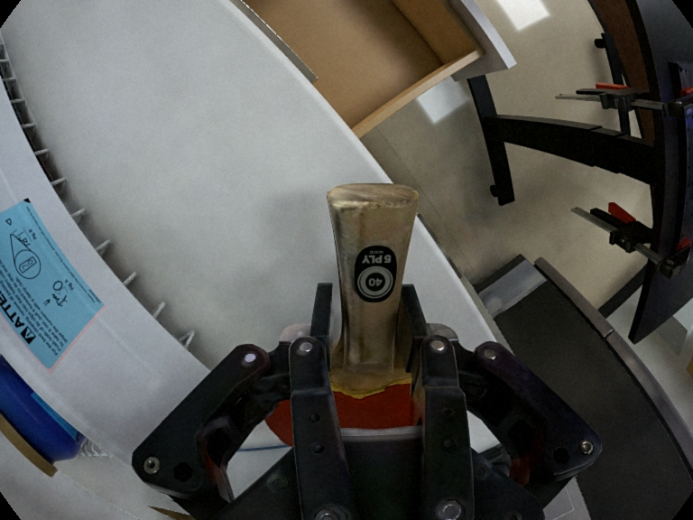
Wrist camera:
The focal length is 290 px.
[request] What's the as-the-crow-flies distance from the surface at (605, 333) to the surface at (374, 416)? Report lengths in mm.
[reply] Around 870 mm.
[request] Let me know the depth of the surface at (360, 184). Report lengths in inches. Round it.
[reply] Close to 4 in.
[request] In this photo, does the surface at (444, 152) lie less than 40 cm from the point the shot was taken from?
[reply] no
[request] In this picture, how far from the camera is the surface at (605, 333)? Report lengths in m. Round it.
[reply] The depth is 0.59 m.
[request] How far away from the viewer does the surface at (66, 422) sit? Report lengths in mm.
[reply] That's 174 mm.
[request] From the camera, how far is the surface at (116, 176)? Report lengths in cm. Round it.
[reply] The depth is 16 cm.
